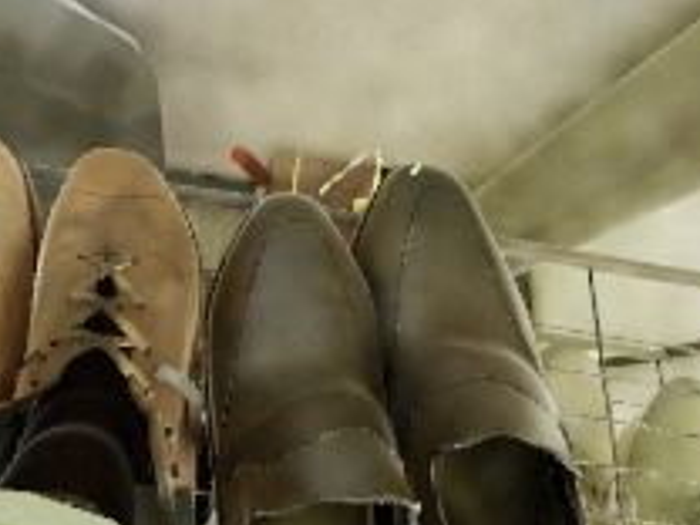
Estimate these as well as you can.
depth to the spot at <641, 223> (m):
0.811
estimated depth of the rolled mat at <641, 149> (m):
0.617
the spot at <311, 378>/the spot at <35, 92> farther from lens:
spot at <35, 92>
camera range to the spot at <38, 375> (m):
0.203
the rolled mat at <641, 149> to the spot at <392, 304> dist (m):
0.366
